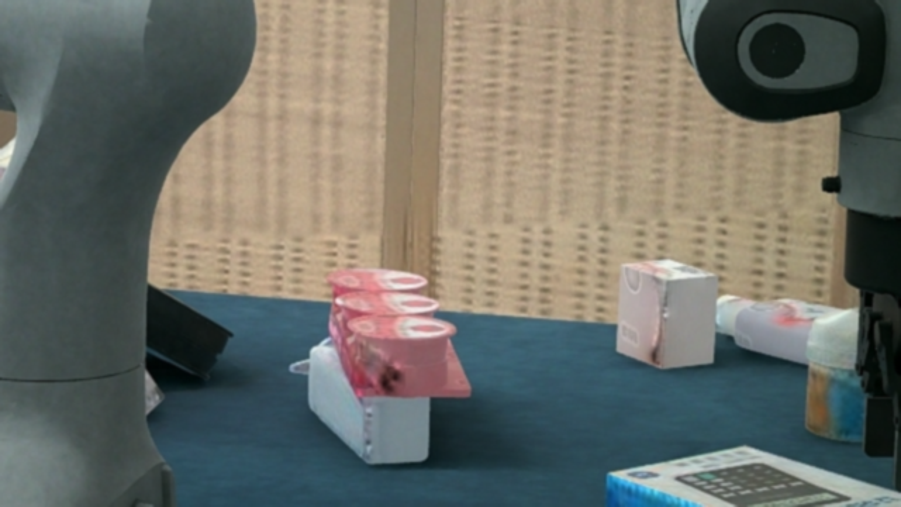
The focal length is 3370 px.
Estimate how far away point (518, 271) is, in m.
3.37
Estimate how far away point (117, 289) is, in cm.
183.8
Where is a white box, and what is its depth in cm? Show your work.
Location: (663, 334)
Edge pixels: (618, 311), (716, 316)
Size in the image = √((716 − 618)² + (316 − 311)²) = 98 px
Real size ≈ 7.7 cm
Distance = focal length × real size ÷ size in the image = 3370 × 7.7 ÷ 98 = 264.8 cm
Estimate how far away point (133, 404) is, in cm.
186.6
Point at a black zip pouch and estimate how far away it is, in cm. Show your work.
Location: (168, 323)
Edge pixels: (162, 358), (191, 308)
Size in the image = √((191 − 162)² + (358 − 308)²) = 58 px
Real size ≈ 4.3 cm
Distance = focal length × real size ÷ size in the image = 3370 × 4.3 ÷ 58 = 249.8 cm
